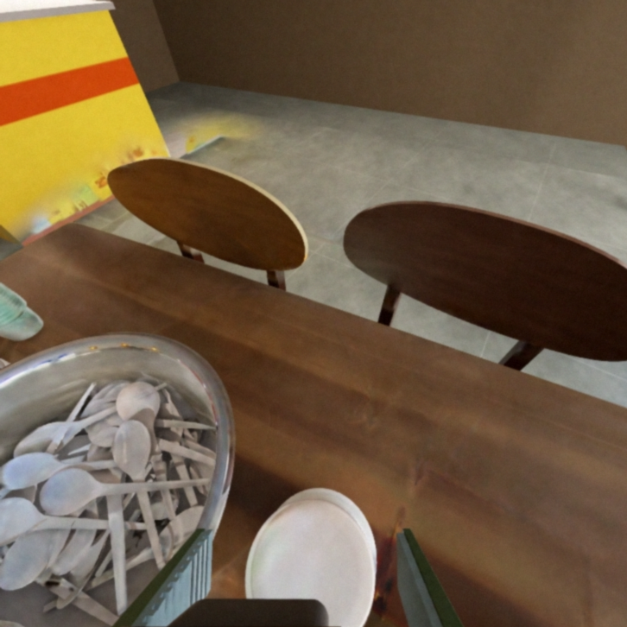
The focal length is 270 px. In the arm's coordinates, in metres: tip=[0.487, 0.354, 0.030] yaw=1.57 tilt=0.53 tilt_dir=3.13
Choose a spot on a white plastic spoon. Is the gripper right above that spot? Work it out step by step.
White plastic spoon: pixel (11, 521)
Spot straight below the gripper: (308, 553)
Error right in the picture ≈ -0.298 m
Error up in the picture ≈ 0.017 m
Picture right, in the arm's axes = (cos(yaw), sin(yaw)) = (cos(1.57), sin(1.57)) = (0.001, 1.000)
Picture up, in the arm's axes = (-sin(yaw), cos(yaw)) = (-1.000, 0.001)
Move = error right * picture right + error up * picture up = -0.298 * (0.001, 1.000) + 0.017 * (-1.000, 0.001) = (-0.017, -0.298) m
New position = tip + move = (0.487, 0.354) + (-0.017, -0.298) = (0.470, 0.056) m
Length of the move = sqrt((-0.017)^2 + (-0.298)^2) = 0.298 m
Lined up (within 0.02 m)? 0.298 >= 0.02, so no
